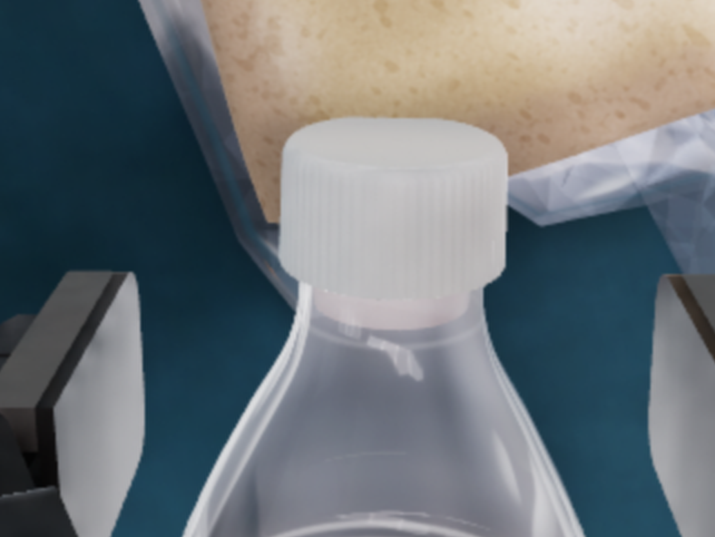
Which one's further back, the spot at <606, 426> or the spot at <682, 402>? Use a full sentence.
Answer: Between the spot at <606, 426> and the spot at <682, 402>, the more distant from the lens is the spot at <606, 426>.
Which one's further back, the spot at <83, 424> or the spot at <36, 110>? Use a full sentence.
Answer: Between the spot at <83, 424> and the spot at <36, 110>, the more distant from the lens is the spot at <36, 110>.
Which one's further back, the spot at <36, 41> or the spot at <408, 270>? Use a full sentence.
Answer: Between the spot at <36, 41> and the spot at <408, 270>, the more distant from the lens is the spot at <36, 41>.
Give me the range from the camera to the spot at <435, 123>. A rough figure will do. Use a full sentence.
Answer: The distance between the camera and the spot at <435, 123> comes out to 8 in.
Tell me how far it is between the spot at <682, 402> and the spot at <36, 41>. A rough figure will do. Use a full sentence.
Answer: Measured in 3D, the distance from the spot at <682, 402> to the spot at <36, 41> is 5 in.
